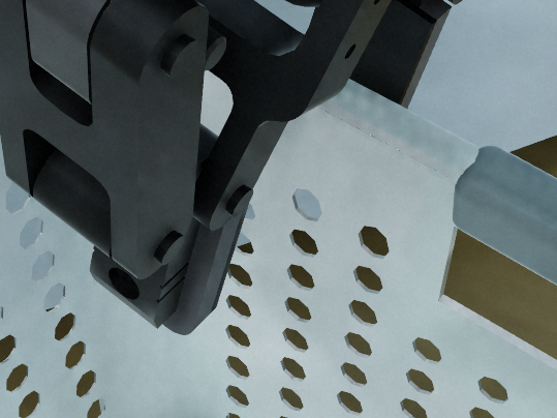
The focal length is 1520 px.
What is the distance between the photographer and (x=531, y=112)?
1.498 feet

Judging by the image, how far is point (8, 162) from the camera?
0.21 m

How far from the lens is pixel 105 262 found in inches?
9.73

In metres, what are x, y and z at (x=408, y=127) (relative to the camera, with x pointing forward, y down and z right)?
(0.263, -0.014, 0.022)

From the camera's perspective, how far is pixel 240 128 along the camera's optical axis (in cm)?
21.3

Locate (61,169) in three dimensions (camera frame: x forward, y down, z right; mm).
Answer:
(208, -5, -30)

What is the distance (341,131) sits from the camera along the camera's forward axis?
26.9 centimetres

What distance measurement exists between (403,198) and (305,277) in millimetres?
220

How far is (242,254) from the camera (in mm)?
320

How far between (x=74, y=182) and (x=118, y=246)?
0.036ft

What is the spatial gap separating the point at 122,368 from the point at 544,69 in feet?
0.52

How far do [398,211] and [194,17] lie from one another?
0.380ft

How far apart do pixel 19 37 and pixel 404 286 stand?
5.18 inches

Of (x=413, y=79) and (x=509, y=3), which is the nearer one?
(x=413, y=79)

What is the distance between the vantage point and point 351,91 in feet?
0.88

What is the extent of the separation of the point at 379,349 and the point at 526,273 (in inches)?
7.35

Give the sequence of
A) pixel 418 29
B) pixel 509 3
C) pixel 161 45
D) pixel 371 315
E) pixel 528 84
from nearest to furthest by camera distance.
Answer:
pixel 161 45 < pixel 418 29 < pixel 509 3 < pixel 528 84 < pixel 371 315

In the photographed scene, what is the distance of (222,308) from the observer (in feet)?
1.12

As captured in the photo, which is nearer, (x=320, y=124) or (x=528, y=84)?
(x=320, y=124)

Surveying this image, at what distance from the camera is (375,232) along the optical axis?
0.50 meters

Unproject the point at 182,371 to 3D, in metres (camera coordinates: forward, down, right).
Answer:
(0.370, 0.040, -0.023)

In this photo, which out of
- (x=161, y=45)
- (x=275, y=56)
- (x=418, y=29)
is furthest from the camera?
(x=418, y=29)
